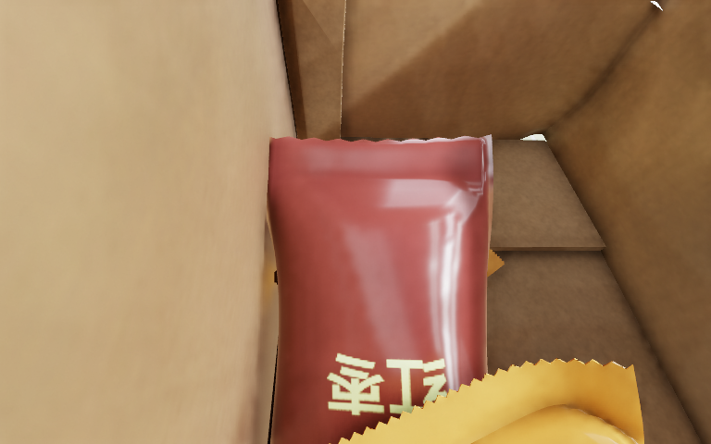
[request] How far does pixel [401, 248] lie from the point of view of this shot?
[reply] Estimated at 8.1cm.
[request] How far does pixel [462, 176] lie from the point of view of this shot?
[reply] Estimated at 10.2cm.
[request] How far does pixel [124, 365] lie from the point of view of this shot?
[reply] Estimated at 3.0cm.
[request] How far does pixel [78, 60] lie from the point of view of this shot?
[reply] Estimated at 2.4cm.
